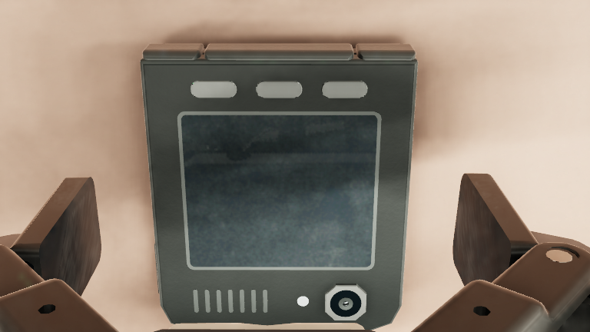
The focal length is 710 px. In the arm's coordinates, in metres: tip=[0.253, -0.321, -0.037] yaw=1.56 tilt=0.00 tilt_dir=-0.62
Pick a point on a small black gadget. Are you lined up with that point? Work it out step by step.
Small black gadget: at (317, 149)
Spot straight below the gripper: (279, 170)
Error right in the image ~ 0.010 m
Error up in the image ~ 0.006 m
Image right, in the arm's axes = (cos(yaw), sin(yaw)) = (cos(1.56), sin(1.56)) = (0.011, 1.000)
Image up, in the arm's axes = (-sin(yaw), cos(yaw)) = (-1.000, 0.011)
Move = error right * image right + error up * image up = 0.010 * (0.011, 1.000) + 0.006 * (-1.000, 0.011) = (-0.006, 0.010) m
New position = tip + move = (0.253, -0.321) + (-0.006, 0.010) = (0.247, -0.311) m
Distance to move = sqrt((-0.006)**2 + 0.010**2) = 0.012 m
Lined up (within 0.02 m)? 0.012 < 0.02, so yes
